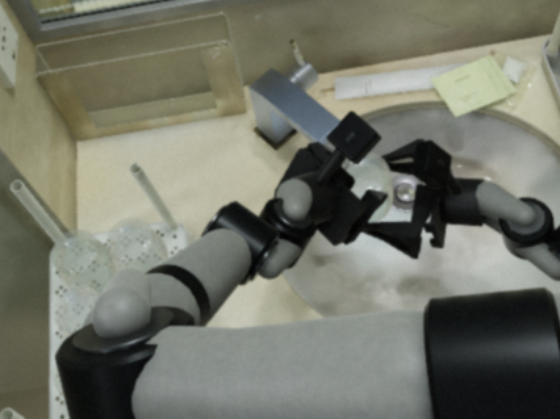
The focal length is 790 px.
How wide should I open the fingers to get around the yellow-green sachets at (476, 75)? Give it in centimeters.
about 8.5 cm
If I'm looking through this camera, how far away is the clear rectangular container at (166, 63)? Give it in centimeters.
about 107.7 cm
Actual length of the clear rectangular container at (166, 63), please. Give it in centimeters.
about 27.3 cm
